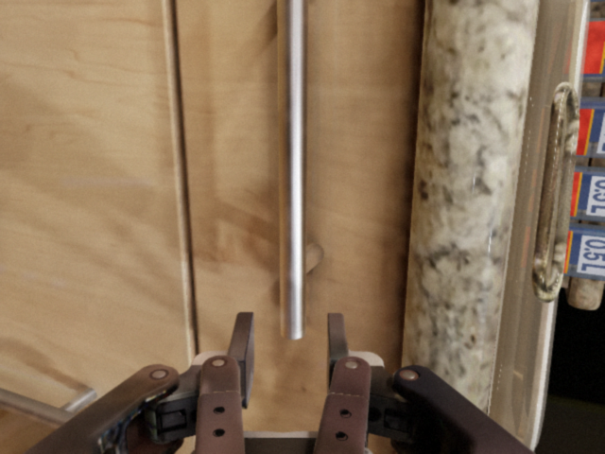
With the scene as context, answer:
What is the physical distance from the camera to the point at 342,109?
0.215 metres

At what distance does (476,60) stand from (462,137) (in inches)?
1.01

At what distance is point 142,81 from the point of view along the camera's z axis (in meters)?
0.252

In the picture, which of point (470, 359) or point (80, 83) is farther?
point (80, 83)

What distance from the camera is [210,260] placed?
268 millimetres

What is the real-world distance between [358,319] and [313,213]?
56 mm

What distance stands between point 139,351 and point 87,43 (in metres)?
0.181

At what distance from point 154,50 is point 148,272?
4.83 inches

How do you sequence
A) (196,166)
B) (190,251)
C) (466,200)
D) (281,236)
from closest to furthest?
(466,200), (281,236), (196,166), (190,251)

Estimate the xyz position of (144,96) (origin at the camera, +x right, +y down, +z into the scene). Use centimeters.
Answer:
(-8.2, -6.7, 25.4)

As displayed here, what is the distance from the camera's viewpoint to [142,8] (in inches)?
9.48

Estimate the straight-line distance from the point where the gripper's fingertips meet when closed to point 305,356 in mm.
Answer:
55

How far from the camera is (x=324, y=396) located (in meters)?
0.260

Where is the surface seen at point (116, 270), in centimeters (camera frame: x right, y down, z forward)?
(-11.2, 2.6, 29.5)

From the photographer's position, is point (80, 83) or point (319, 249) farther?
point (80, 83)

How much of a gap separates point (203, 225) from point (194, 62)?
8.3 cm

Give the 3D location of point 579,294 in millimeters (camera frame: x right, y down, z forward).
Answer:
(340, 83, 602)

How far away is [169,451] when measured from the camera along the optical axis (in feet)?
0.512

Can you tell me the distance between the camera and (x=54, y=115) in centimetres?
28.3

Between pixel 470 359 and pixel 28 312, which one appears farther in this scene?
pixel 28 312

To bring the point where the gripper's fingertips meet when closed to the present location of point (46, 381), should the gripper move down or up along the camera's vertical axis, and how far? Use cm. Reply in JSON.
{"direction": "down", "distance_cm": 6.6}

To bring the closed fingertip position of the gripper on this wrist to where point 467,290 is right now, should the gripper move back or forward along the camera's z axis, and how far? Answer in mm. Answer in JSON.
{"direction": "back", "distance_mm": 23}

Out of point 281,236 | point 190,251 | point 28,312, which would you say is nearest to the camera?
point 281,236

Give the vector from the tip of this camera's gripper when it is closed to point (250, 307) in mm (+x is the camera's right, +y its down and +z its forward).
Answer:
(-22, -1, 56)

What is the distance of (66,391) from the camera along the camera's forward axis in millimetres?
347

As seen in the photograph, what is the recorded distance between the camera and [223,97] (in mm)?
238

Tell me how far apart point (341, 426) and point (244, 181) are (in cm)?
14.6
